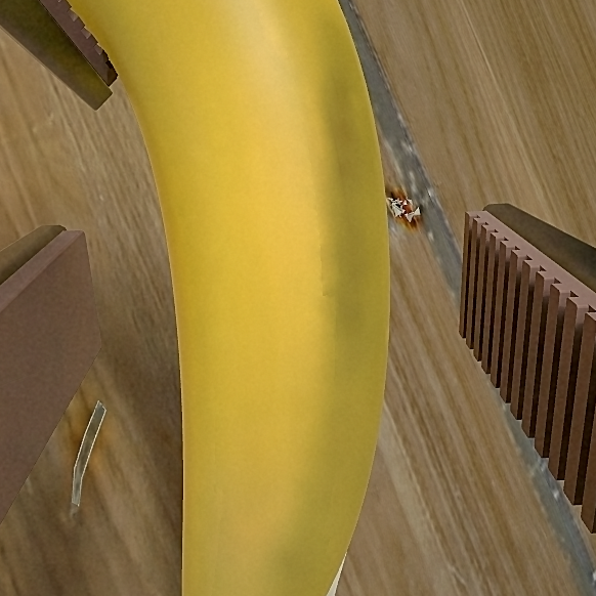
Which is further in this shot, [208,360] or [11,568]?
[11,568]

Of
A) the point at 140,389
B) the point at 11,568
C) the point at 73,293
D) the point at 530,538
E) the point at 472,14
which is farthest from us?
the point at 472,14

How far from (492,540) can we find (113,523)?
177mm

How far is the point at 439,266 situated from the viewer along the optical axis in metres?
0.33

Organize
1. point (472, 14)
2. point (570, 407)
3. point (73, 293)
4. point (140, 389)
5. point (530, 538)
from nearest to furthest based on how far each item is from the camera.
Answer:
1. point (570, 407)
2. point (73, 293)
3. point (140, 389)
4. point (530, 538)
5. point (472, 14)

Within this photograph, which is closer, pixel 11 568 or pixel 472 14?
pixel 11 568

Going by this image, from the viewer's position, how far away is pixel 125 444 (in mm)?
228

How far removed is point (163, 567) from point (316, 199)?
0.18 meters

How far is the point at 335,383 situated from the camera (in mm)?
95

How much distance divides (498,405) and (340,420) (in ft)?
0.84

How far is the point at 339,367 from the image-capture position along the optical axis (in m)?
0.10

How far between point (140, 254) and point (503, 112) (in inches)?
9.55

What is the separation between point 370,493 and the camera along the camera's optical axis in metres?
0.28

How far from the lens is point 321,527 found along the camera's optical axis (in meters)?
0.10

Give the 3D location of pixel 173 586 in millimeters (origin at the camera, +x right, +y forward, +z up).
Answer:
(-42, 226, -98)

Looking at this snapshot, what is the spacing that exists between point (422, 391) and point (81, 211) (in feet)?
0.55

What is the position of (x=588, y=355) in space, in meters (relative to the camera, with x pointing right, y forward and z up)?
(0.026, 0.062, -0.005)

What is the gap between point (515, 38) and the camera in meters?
0.41

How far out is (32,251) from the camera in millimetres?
87

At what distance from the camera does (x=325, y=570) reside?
0.333ft

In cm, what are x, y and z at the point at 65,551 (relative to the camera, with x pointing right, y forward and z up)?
(-7.4, 21.0, -8.0)

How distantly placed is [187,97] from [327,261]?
2.9 centimetres
